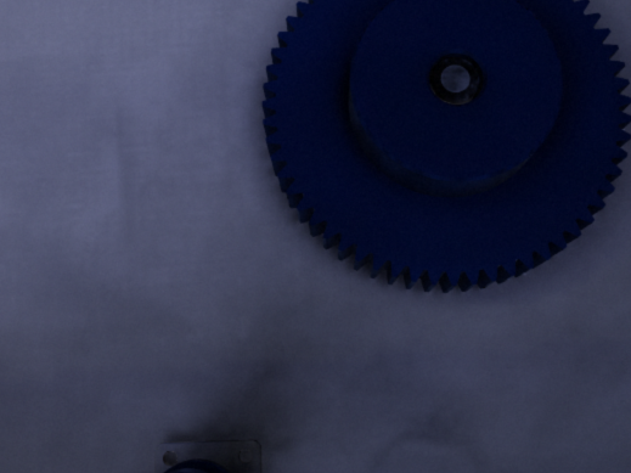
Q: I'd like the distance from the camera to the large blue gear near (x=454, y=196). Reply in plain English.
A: Somewhere near 5.1 in.
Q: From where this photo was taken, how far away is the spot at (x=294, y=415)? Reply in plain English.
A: Approximately 5.2 in.
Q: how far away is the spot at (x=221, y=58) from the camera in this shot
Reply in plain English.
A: It's 5.7 in away.
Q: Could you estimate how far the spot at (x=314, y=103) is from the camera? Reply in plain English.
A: Approximately 5.2 in.
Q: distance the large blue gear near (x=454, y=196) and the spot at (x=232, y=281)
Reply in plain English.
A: Straight line: 1.6 in.
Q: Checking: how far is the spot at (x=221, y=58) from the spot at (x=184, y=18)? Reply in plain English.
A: About 0.4 in.
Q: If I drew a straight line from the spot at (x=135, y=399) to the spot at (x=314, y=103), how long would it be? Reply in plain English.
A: About 2.3 in, straight-line.
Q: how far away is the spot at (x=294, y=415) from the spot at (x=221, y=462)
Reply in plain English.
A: Somewhere around 0.6 in.
